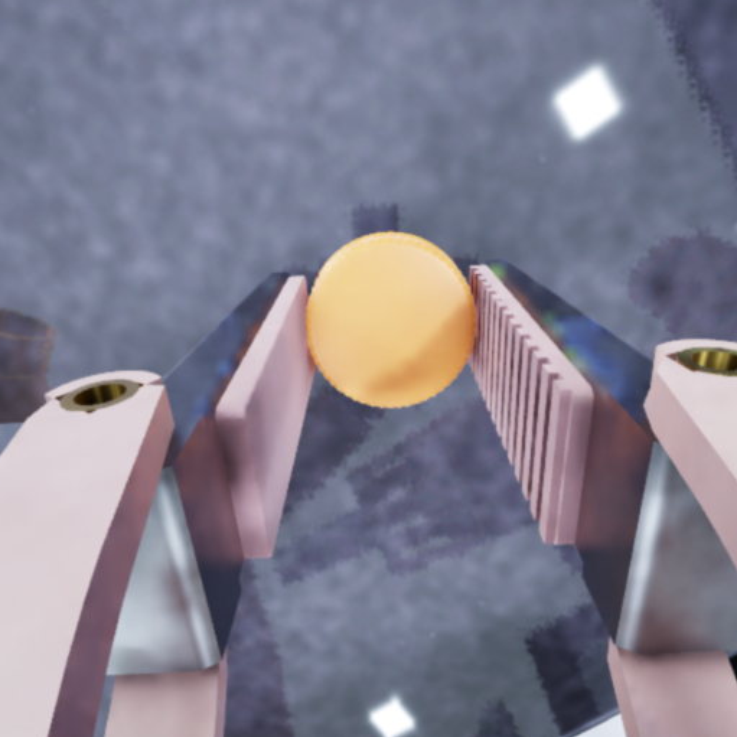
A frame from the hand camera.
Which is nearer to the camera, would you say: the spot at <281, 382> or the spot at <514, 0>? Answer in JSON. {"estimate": "spot at <281, 382>"}
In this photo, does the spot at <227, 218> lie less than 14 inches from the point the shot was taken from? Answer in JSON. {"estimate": true}
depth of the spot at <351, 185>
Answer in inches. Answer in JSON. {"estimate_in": 6}
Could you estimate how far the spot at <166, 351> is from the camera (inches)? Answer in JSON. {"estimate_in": 6}
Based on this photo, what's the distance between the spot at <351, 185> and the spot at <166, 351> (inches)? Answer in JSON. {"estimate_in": 3}
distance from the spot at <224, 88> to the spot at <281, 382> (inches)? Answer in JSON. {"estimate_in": 4}
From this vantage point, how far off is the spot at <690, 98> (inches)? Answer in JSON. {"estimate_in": 6}
